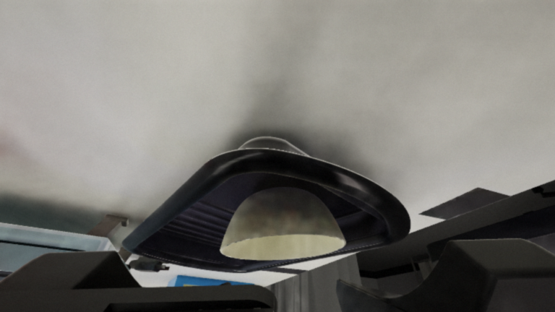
Query: Camera-to-cream bowl near (292, 219) range?
[A] 12.9 inches [B] 7.4 inches [C] 4.2 inches
Result: C
Query: Camera-to-spot at (133, 196) range?
[A] 6.9 inches [B] 26.2 inches [C] 13.5 inches [D] 3.6 inches
Result: A
Query: Camera-to-spot at (194, 12) range?
[A] 1.7 inches [B] 2.7 inches
Result: B
Query: Camera-to-spot at (215, 147) range?
[A] 4.8 inches [B] 10.0 inches
Result: A
